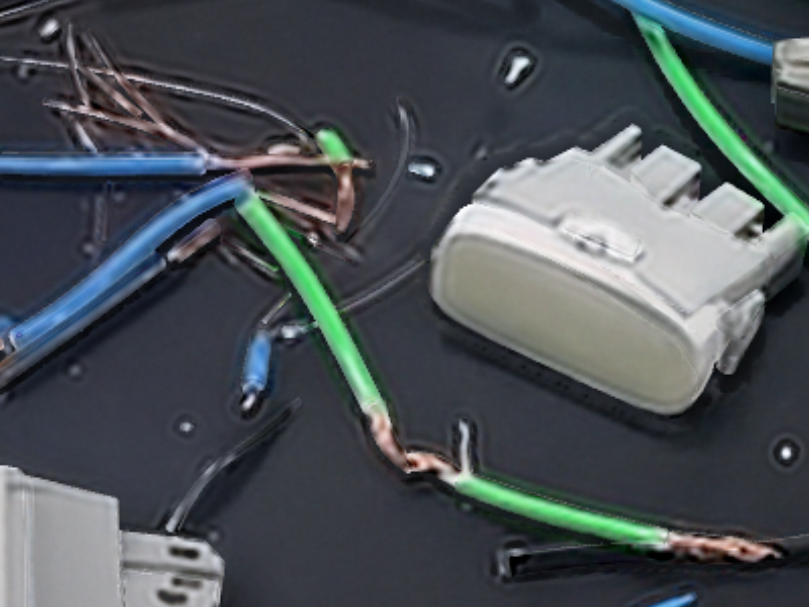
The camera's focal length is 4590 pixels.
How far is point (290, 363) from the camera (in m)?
0.64
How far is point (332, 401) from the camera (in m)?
0.63
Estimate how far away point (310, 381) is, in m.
0.63
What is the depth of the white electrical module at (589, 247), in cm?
63.3
